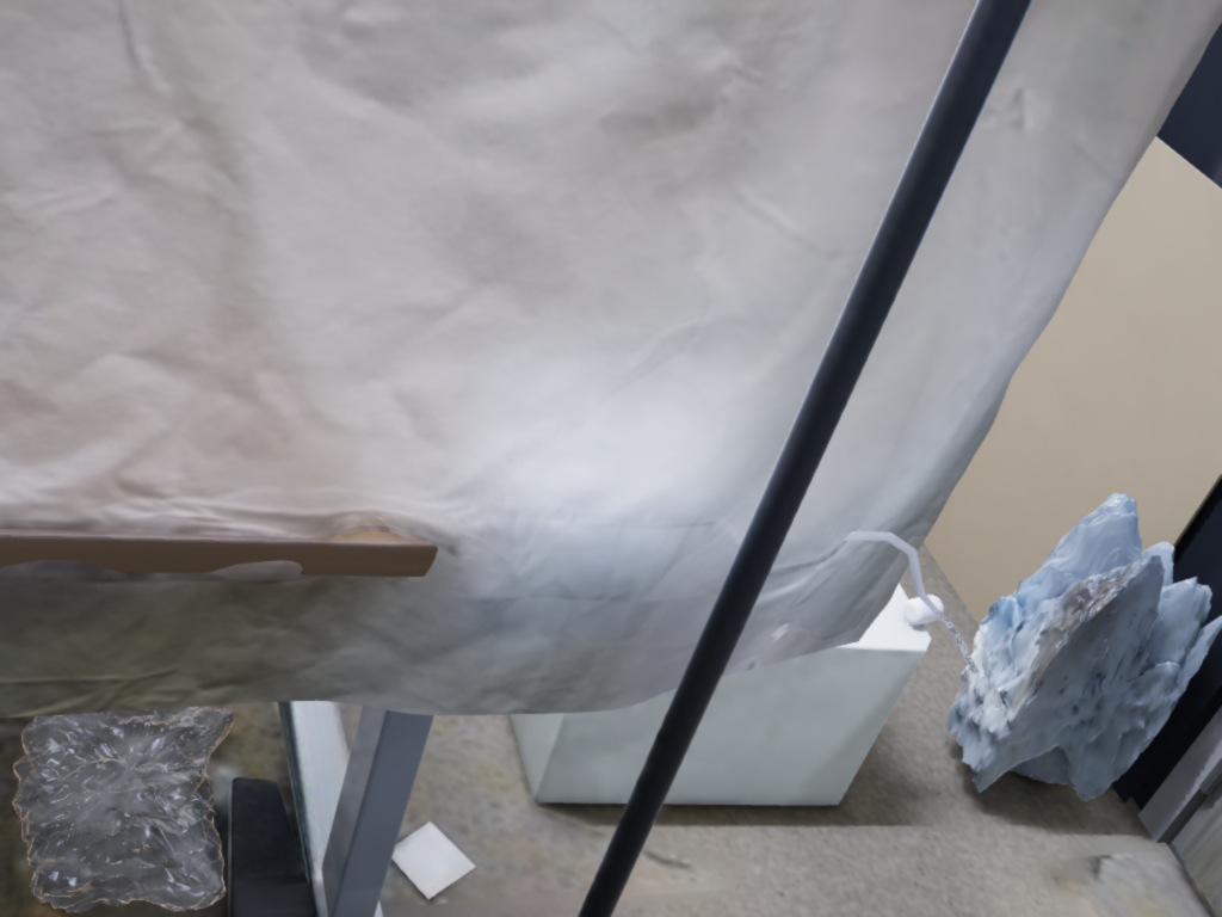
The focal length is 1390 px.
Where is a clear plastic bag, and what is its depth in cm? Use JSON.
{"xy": [149, 822], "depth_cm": 153.5}
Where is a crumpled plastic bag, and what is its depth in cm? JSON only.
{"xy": [1109, 609], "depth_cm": 179.7}
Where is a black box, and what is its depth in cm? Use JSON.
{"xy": [253, 848], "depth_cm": 158.3}
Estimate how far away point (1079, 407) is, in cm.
216.8
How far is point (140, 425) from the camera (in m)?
0.690
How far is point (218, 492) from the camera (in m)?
0.725
